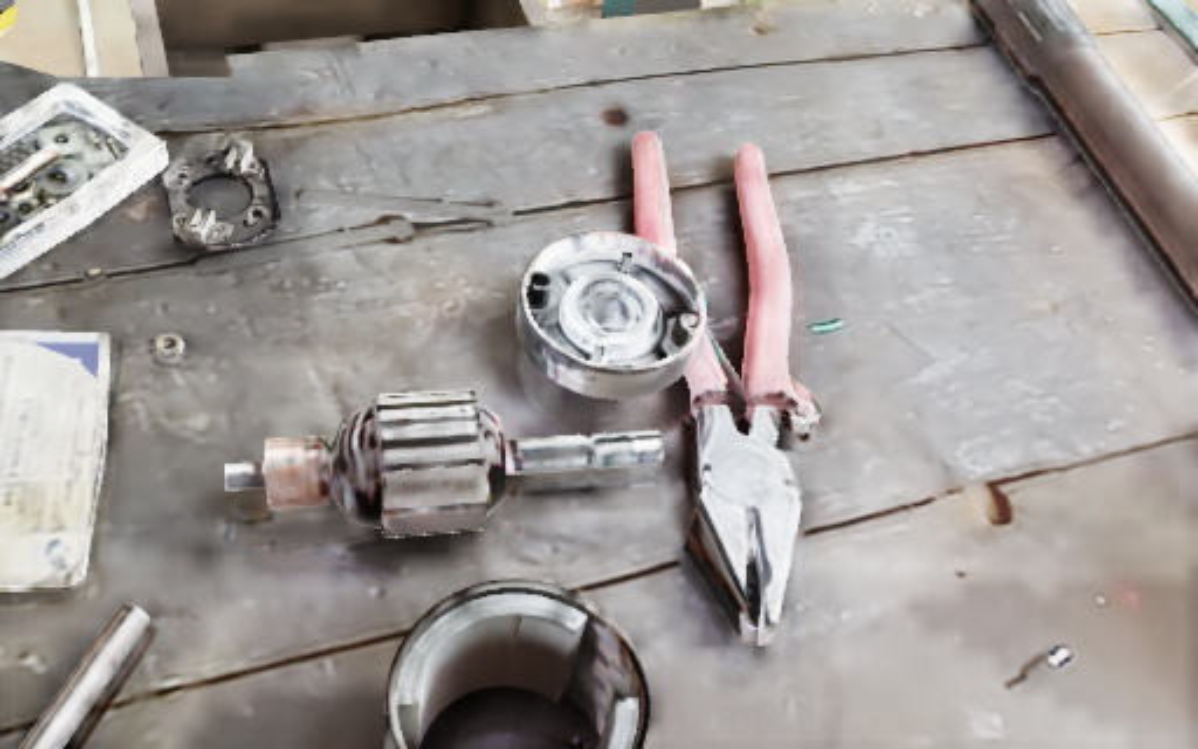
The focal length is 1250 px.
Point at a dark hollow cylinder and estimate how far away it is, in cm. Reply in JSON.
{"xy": [536, 640], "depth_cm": 30.4}
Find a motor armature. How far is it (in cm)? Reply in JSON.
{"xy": [462, 469], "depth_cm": 32.9}
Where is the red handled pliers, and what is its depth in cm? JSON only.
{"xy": [749, 464], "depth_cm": 37.0}
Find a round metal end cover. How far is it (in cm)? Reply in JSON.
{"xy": [635, 326], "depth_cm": 38.3}
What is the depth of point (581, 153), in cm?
46.7
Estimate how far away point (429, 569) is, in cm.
34.8
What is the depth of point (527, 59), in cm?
49.8
